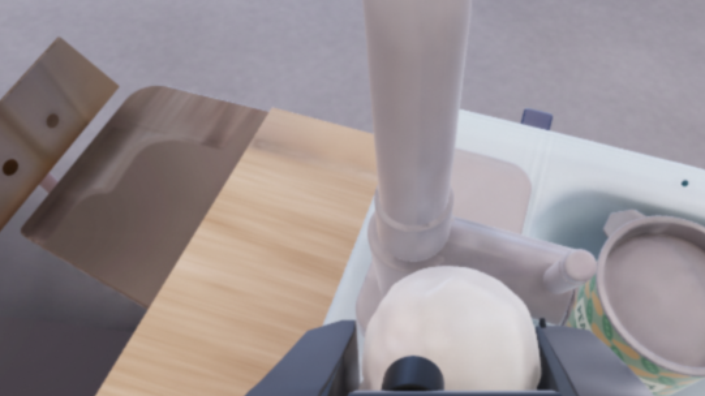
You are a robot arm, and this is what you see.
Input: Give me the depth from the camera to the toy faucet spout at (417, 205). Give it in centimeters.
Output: 13.3 centimetres
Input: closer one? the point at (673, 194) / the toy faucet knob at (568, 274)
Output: the toy faucet knob at (568, 274)
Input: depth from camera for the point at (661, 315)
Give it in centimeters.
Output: 19.5 centimetres
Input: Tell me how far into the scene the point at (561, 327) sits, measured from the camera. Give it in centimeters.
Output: 11.9 centimetres
